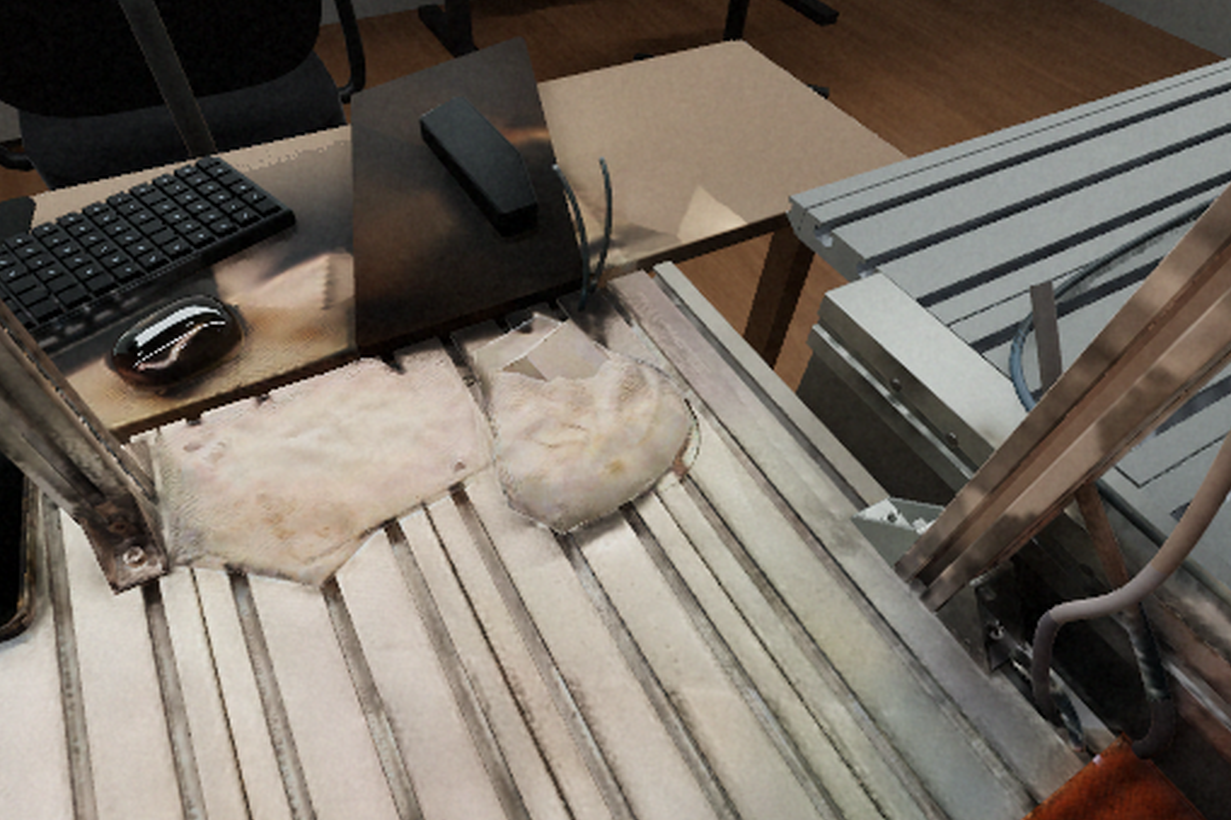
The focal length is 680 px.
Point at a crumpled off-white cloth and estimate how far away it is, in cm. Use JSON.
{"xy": [598, 453], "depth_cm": 37.7}
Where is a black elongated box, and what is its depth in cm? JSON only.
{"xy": [504, 204], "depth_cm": 50.1}
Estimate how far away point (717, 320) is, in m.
0.474
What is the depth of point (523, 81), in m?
0.651
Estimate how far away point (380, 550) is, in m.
0.363
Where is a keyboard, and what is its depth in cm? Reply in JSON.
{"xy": [199, 233], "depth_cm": 50.3}
